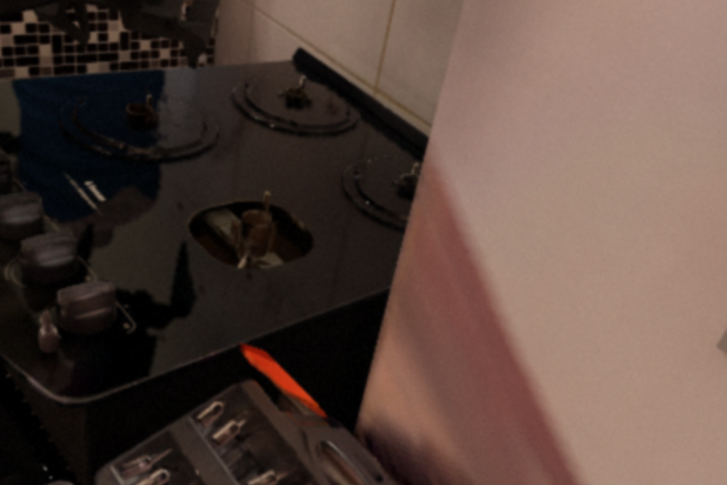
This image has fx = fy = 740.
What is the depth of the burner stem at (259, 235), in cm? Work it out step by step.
Actual span ≈ 4.7 cm
Endpoints: (245, 211), (270, 253)
Span in the image = √((270 - 245)² + (253 - 211)²) = 49 px
Distance = focal length · actual span / span in the image = 740 · 4.7 / 49 = 71.0 cm
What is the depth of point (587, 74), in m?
0.344
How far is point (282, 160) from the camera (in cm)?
85.5
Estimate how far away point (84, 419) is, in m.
0.543
